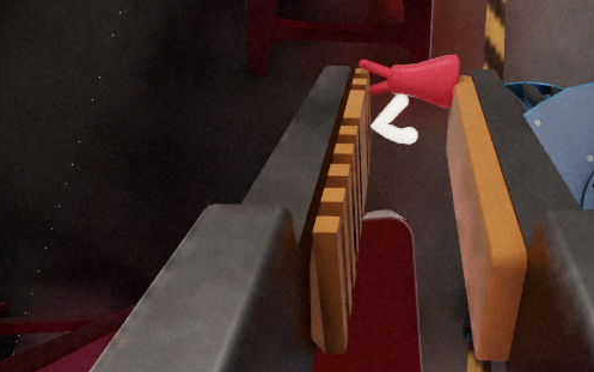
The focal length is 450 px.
(1) I want to know how far the spot at (440, 14) is from the spot at (155, 159).
[1] 14.8 in
[2] 28.8 in
[3] 7.6 in
[4] 3.9 in
Solution: [2] 28.8 in
(2) From the camera's point of view, how much farther is the spot at (29, 157) than the spot at (389, 299)?
[1] 38.2 in
[2] 67.2 in
[3] 21.7 in
Solution: [3] 21.7 in
(3) Depth to the spot at (155, 159), please.
[1] 19.6 in
[2] 13.5 in
[3] 41.6 in
[4] 28.5 in
Solution: [3] 41.6 in
(4) Estimate the camera's range to the spot at (365, 285).
[1] 2.9 in
[2] 10.8 in
[3] 21.0 in
[4] 5.6 in
Solution: [3] 21.0 in
(5) Distance between the spot at (389, 299) and the spot at (539, 85) please
[1] 35.5 in
[2] 22.4 in
Solution: [2] 22.4 in
(6) Now find how far the spot at (365, 285) is from the spot at (29, 157).
[1] 17.6 in
[2] 32.6 in
Solution: [2] 32.6 in
(7) the spot at (351, 361) further from lens than the spot at (440, 14)
[1] No
[2] Yes
Solution: [1] No
